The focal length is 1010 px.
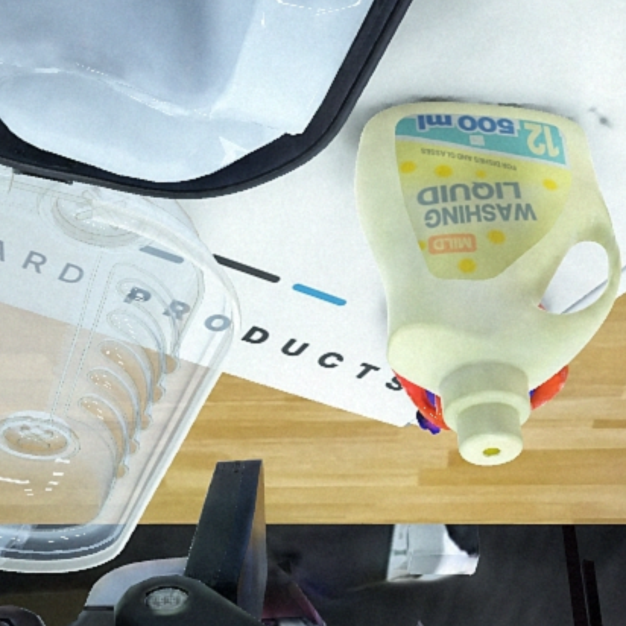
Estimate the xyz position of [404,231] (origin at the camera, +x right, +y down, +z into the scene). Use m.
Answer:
(0.021, -0.019, 0.236)

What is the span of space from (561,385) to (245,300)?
0.11 meters

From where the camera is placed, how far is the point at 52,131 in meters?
0.21

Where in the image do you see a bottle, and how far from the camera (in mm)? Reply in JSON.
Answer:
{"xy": [471, 310], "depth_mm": 220}

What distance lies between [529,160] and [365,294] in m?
0.09

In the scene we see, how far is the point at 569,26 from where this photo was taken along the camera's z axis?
0.24 meters

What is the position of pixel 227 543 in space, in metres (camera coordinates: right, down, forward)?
(-0.011, 0.030, 0.130)

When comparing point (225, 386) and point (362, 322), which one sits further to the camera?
point (225, 386)

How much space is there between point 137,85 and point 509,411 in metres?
0.10

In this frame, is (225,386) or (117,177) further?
(225,386)

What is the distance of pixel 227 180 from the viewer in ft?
0.74

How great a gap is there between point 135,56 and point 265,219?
0.350ft

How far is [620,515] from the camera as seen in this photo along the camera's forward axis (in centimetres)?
73.1

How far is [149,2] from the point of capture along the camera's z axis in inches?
7.85

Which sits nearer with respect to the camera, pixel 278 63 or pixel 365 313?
pixel 278 63

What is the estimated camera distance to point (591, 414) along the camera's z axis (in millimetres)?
611

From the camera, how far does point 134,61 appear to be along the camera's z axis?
0.19 meters

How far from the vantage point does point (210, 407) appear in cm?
61.3
